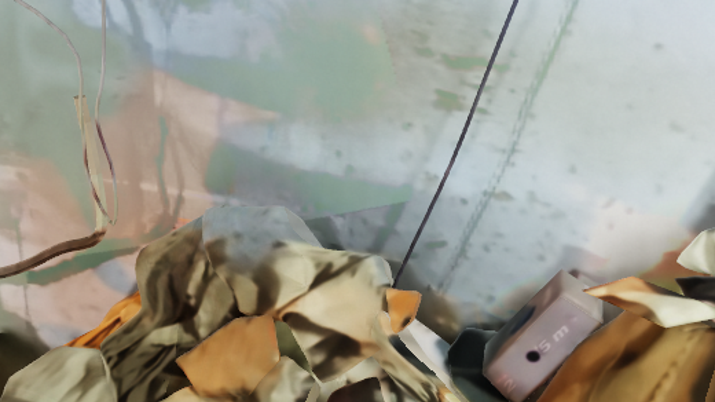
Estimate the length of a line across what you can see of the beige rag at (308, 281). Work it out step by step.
Actual size ≈ 25.3 cm
Endpoints: (224, 207), (371, 336)
Apparent size = sqrt((371 - 224)^2 + (336 - 207)^2) = 196 px
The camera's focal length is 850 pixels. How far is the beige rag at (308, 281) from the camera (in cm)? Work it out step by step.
Depth = focal length * actual size / apparent size = 850 * 25.3 / 196 = 109.7 cm
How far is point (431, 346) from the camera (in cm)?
124.1
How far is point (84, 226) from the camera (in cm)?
133.1
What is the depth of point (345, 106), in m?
1.18
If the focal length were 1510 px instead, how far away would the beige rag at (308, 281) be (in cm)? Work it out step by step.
Depth = focal length * actual size / apparent size = 1510 * 25.3 / 196 = 194.9 cm
